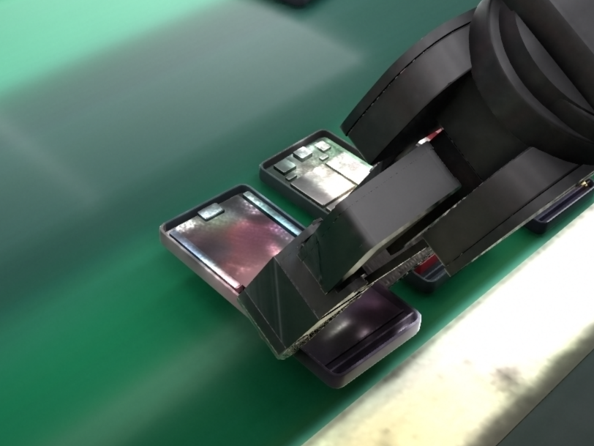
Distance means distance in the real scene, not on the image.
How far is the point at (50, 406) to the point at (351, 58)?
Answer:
29.3 centimetres
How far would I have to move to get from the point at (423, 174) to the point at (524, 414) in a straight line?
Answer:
15.0 centimetres
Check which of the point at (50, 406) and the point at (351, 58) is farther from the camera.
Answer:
The point at (351, 58)
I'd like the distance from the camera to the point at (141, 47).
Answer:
57.1 centimetres
